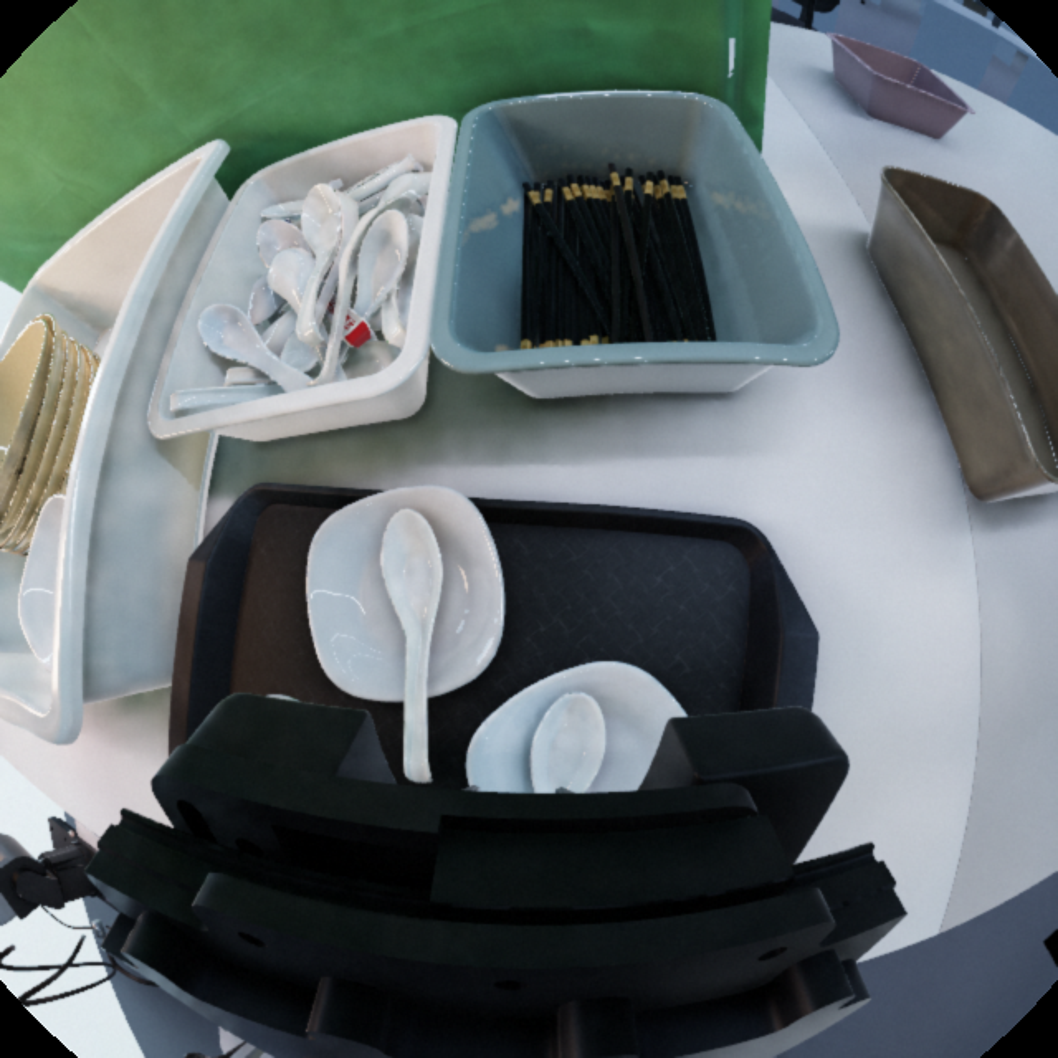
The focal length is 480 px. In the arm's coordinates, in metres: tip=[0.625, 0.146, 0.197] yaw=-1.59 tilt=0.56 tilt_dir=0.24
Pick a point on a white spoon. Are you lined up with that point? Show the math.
White spoon: at (419, 590)
Going straight down, the gripper lands at: (551, 732)
Error right in the picture ≈ -0.085 m
Error up in the picture ≈ 0.081 m
Picture right, in the arm's axes = (cos(yaw), sin(yaw)) = (cos(-1.59), sin(-1.59)) = (-0.019, -1.000)
Picture up, in the arm's axes = (-sin(yaw), cos(yaw)) = (1.000, -0.019)
Move = error right × picture right + error up × picture up = -0.085 × (-0.019, -1.000) + 0.081 × (1.000, -0.019) = (0.083, 0.083) m
Goal = tip + move = (0.625, 0.146) + (0.083, 0.083) = (0.708, 0.229) m
Length of the move = √(0.083² + 0.083²) = 0.117 m
Lined up (within 0.02 m)? 0.117 ≥ 0.02, so no
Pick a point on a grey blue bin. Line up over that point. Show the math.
Grey blue bin: at (754, 318)
Going straight down, the gripper lands at: (551, 732)
Error right in the picture ≈ 0.139 m
Error up in the picture ≈ 0.265 m
Picture right, in the arm's axes = (cos(yaw), sin(yaw)) = (cos(-1.59), sin(-1.59)) = (-0.019, -1.000)
Picture up, in the arm's axes = (-sin(yaw), cos(yaw)) = (1.000, -0.019)
Move = error right × picture right + error up × picture up = 0.139 × (-0.019, -1.000) + 0.265 × (1.000, -0.019) = (0.262, -0.144) m
Goal = tip + move = (0.625, 0.146) + (0.262, -0.144) = (0.887, 0.002) m
Length of the move = √(0.262² + (-0.144)²) = 0.299 m
Lined up before moving (within 0.02 m)? 0.299 ≥ 0.02, so no
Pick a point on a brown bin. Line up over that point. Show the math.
Brown bin: at (1002, 376)
Going straight down, the gripper lands at: (551, 732)
Error right in the picture ≈ 0.309 m
Error up in the picture ≈ 0.206 m
Picture right, in the arm's axes = (cos(yaw), sin(yaw)) = (cos(-1.59), sin(-1.59)) = (-0.019, -1.000)
Picture up, in the arm's axes = (-sin(yaw), cos(yaw)) = (1.000, -0.019)
Move = error right × picture right + error up × picture up = 0.309 × (-0.019, -1.000) + 0.206 × (1.000, -0.019) = (0.200, -0.313) m
Goal = tip + move = (0.625, 0.146) + (0.200, -0.313) = (0.825, -0.167) m
Length of the move = √(0.200² + (-0.313)²) = 0.371 m
Lined up before moving (within 0.02 m)? 0.371 ≥ 0.02, so no
